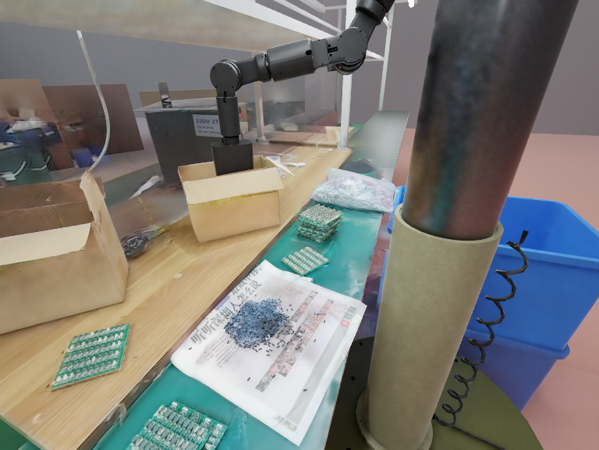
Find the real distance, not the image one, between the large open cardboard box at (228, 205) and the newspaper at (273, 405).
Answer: approximately 45.7 centimeters
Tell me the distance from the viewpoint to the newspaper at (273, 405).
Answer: approximately 37.6 centimeters
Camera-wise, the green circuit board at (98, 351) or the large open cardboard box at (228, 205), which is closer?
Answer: the green circuit board
